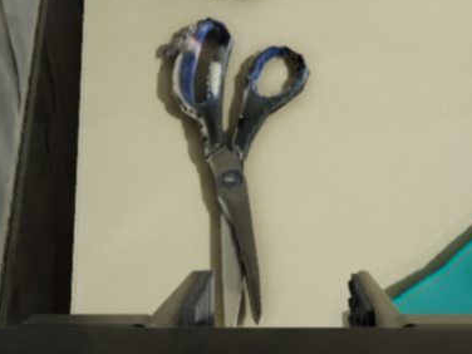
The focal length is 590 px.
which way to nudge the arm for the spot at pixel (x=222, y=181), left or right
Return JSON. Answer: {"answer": "left"}
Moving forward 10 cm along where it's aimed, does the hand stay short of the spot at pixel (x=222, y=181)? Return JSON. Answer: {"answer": true}
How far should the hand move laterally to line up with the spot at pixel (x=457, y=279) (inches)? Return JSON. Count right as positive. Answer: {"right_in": 3.5}
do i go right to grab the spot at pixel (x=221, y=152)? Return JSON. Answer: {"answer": false}
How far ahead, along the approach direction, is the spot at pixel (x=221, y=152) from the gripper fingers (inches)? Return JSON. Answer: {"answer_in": 6.0}
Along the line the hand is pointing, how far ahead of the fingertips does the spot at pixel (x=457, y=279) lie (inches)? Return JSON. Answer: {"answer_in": 4.7}
